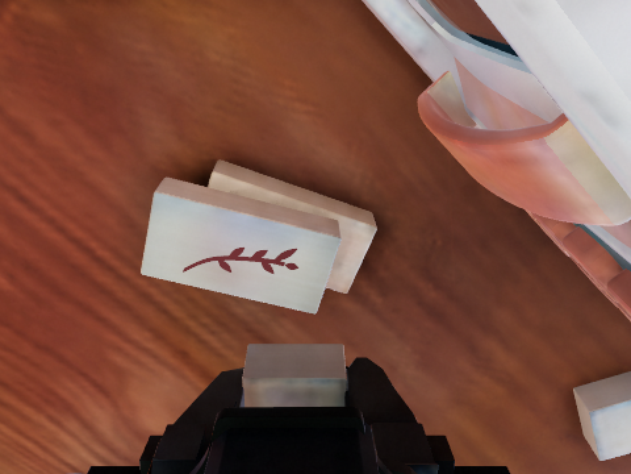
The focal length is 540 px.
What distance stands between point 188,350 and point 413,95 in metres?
0.138

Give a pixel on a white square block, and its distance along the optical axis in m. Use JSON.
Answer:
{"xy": [621, 398], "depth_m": 0.229}

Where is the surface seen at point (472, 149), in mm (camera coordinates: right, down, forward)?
(26, -15, 92)

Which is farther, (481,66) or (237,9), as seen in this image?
(237,9)

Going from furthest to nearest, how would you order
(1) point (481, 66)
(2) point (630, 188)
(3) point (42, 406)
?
(3) point (42, 406), (1) point (481, 66), (2) point (630, 188)

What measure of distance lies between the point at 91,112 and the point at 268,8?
7.1 centimetres

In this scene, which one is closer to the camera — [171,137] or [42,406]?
[171,137]

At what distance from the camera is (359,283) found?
0.218 m

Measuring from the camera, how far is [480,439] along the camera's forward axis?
25.5 centimetres

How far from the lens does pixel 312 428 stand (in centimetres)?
9.6

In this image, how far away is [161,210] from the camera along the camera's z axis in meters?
0.171

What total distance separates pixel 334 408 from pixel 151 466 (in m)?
0.049

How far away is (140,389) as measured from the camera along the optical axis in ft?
0.780

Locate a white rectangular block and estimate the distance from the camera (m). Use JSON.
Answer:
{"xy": [235, 244], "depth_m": 0.176}

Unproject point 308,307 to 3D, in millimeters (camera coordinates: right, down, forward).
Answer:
(-3, 24, 187)

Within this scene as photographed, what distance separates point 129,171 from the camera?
0.196 meters

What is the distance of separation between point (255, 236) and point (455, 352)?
11.0 cm

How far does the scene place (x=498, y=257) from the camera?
214 millimetres

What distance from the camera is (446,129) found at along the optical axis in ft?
0.353
